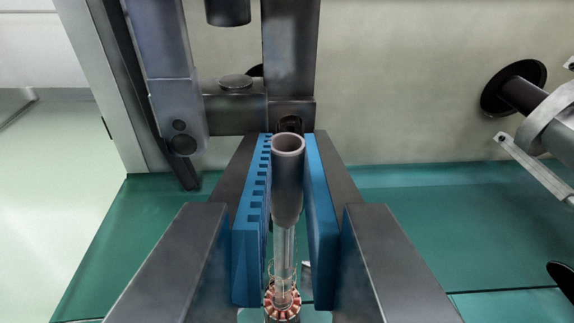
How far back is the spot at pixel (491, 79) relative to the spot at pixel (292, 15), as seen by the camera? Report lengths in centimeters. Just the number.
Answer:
25.1
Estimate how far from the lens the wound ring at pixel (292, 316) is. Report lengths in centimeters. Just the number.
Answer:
13.0
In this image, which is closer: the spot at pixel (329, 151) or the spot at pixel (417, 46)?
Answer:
spot at pixel (329, 151)
